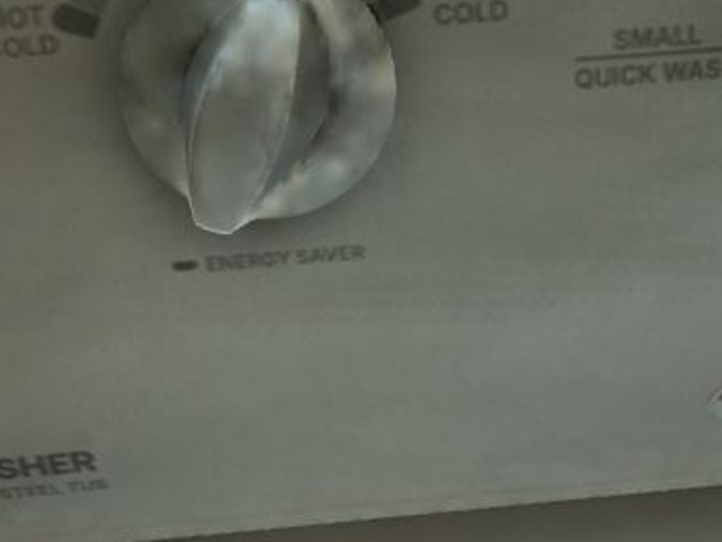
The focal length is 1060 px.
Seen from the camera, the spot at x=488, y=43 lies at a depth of 15.2cm.
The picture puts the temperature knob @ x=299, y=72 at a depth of 13.3cm.
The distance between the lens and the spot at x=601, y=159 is 15.8cm.
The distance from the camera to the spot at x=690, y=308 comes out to 17.0cm.
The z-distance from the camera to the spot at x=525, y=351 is 17.4cm.
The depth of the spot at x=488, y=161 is 15.9cm.
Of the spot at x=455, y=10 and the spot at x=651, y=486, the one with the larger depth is the spot at x=651, y=486.
